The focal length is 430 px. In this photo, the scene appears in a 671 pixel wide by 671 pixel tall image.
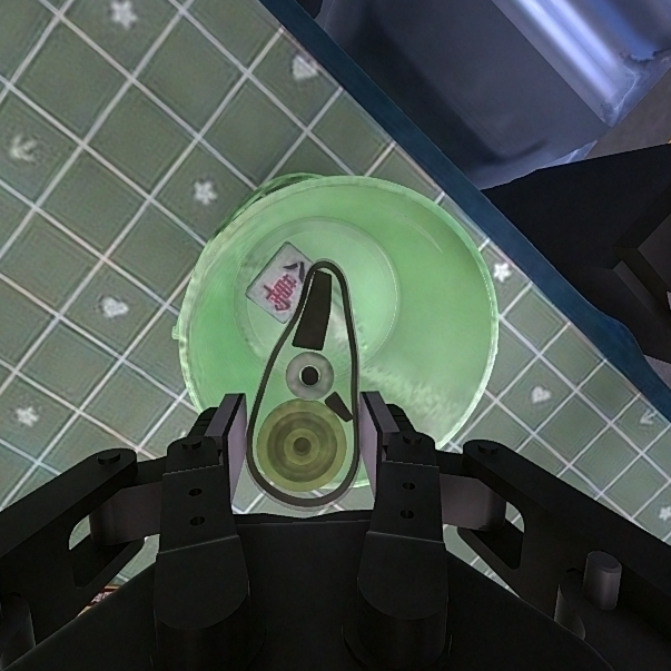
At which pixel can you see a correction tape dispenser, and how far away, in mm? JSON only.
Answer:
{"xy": [307, 375], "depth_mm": 152}

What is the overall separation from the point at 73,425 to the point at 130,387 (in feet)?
0.16

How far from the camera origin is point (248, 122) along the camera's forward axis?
0.27m

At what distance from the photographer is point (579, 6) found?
12.44 inches

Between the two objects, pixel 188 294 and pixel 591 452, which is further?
pixel 591 452

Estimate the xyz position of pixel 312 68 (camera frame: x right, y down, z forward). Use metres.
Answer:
(-0.015, -0.168, 0.265)

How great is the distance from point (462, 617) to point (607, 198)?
447 mm

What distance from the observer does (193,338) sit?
0.19 m

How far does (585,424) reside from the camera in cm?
36.6

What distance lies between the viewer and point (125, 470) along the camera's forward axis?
0.10 m

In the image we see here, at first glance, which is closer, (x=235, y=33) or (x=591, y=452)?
(x=235, y=33)

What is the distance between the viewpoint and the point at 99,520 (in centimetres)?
10.0

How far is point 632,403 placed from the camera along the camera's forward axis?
0.37 meters

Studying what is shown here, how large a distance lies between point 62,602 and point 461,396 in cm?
18.2

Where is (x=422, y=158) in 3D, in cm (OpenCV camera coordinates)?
(5.9, -12.1, 29.0)

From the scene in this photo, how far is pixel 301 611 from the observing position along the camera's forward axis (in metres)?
0.06

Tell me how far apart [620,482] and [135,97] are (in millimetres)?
483

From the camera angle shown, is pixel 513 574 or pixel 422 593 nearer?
pixel 422 593
